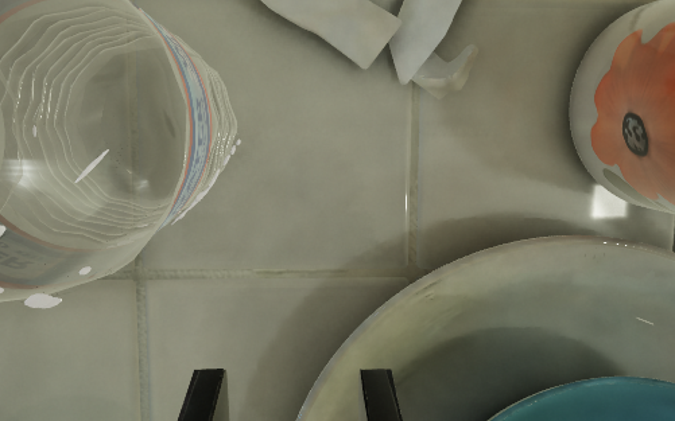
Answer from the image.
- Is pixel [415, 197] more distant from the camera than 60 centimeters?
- nope
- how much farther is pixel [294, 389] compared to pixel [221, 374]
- Looks like 13.1 centimeters.
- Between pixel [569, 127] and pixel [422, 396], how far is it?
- I get 12.5 centimeters.
